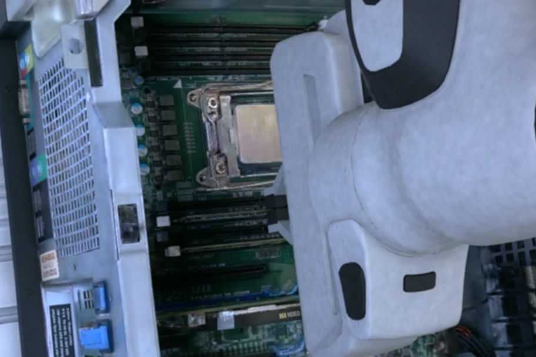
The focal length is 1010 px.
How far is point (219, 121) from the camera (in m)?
0.71
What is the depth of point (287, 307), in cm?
63.8
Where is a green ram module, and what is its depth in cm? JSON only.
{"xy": [262, 242], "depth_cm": 68.7}
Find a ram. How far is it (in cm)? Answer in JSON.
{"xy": [229, 215], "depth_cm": 67.2}
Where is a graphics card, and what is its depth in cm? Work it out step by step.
Position in the image: (263, 310)
Edge pixels: (226, 300), (230, 328)
Size in pixels = √((230 - 226)² + (328 - 300)²) = 28 px
Actual size ≈ 1.8 cm
Depth = focal length · actual size / size in pixels = 1010 · 1.8 / 28 = 64.9 cm
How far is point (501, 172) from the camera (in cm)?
42.8
